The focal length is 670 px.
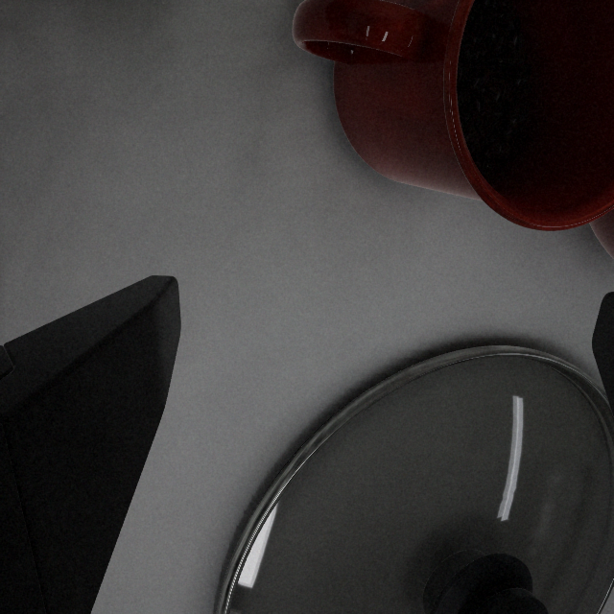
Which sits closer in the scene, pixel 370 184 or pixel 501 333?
pixel 370 184

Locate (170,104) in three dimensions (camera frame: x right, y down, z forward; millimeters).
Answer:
(-46, -69, 228)

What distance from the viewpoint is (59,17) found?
207 millimetres

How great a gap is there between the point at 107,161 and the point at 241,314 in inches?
2.94

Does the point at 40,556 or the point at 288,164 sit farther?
the point at 288,164

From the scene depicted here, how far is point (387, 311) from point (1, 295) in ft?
0.494

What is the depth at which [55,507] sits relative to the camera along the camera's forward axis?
70 mm

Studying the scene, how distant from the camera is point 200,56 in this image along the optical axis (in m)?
0.228

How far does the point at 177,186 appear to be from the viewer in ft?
0.775

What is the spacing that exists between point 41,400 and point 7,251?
172 millimetres

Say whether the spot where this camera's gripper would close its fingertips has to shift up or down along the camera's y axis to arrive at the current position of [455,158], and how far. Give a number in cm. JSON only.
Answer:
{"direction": "up", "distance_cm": 4.5}

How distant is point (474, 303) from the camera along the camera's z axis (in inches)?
12.10

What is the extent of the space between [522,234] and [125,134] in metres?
0.182

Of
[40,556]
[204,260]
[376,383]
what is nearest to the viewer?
[40,556]

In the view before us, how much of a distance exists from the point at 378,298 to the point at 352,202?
43 millimetres

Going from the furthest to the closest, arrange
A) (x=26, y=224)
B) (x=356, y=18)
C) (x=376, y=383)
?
1. (x=376, y=383)
2. (x=26, y=224)
3. (x=356, y=18)

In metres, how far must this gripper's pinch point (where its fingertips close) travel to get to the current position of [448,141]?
0.100

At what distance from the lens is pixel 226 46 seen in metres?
0.230

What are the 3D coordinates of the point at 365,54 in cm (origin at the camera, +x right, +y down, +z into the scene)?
(1.9, -8.3, 22.2)

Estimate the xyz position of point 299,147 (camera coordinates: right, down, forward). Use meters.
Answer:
(-0.003, -0.060, 0.251)

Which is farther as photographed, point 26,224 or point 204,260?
point 204,260

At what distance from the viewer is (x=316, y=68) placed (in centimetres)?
24.6

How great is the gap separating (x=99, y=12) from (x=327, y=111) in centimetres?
8.6

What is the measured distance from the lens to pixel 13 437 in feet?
0.198

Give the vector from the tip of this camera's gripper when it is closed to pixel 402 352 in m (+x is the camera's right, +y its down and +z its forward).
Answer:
(0.029, 0.019, 0.188)

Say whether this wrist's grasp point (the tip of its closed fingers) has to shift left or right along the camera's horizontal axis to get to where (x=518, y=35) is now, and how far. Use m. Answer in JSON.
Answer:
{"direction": "right", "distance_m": 0.064}

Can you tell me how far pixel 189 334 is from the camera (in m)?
0.253
